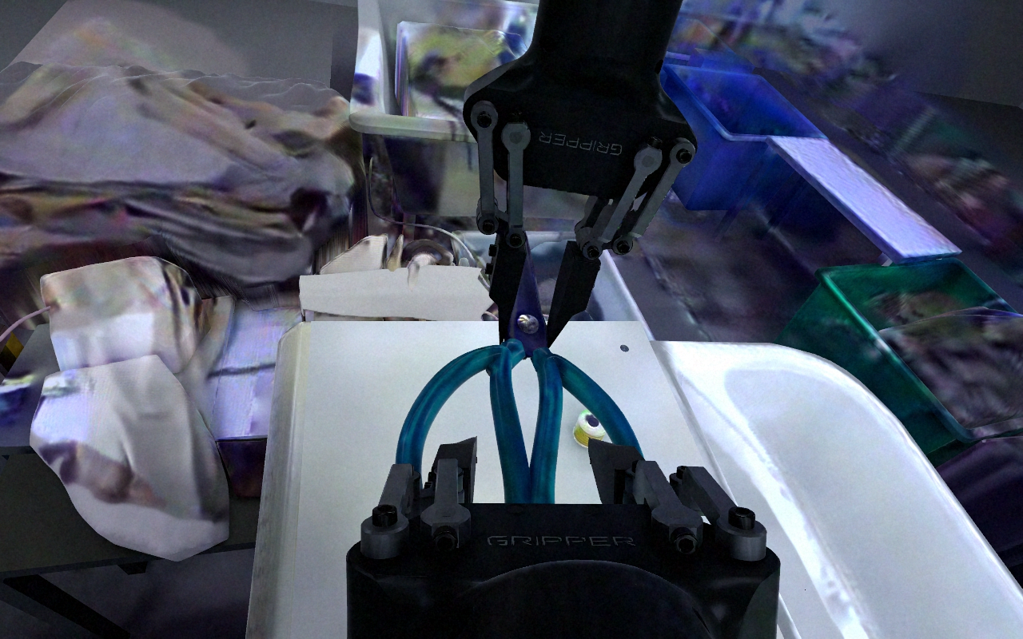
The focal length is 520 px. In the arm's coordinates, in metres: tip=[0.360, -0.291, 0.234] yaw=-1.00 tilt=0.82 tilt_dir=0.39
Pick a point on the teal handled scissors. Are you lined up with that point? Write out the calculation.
Teal handled scissors: pixel (498, 363)
Going straight down, the gripper lands at: (465, 577)
Gap right in the image: about -0.017 m, ignoring height (the point only appears right of the landing spot because of the viewpoint)
Gap up in the image: about 0.037 m
Image right, in the arm's axes = (cos(yaw), sin(yaw)) = (cos(-1.00), sin(-1.00)) = (0.540, -0.841)
Image up, in the arm's axes = (-sin(yaw), cos(yaw)) = (0.841, 0.540)
Move = gap right * image right + gap up * image up = -0.017 * (0.540, -0.841) + 0.037 * (0.841, 0.540) = (0.022, 0.034) m
New position = tip + move = (0.360, -0.291) + (0.022, 0.034) = (0.382, -0.257) m
Distance to move = sqrt(0.022^2 + 0.034^2) = 0.040 m
Lined up (within 0.02 m)? 0.040 >= 0.02, so no
